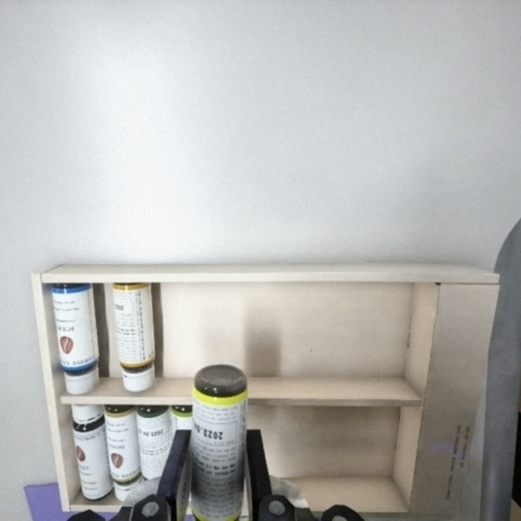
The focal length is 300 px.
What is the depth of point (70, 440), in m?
0.217
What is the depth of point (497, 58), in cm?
17.9
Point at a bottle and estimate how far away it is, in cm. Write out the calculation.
Pixel: (218, 497)
Opposite edges: (191, 442), (245, 443)
Size in pixels = √((245 − 191)² + (443 − 442)²) = 54 px
Actual size ≈ 2.3 cm
Depth = focal length × actual size ÷ size in pixels = 300 × 2.3 ÷ 54 = 12.8 cm
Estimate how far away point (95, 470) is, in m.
0.212
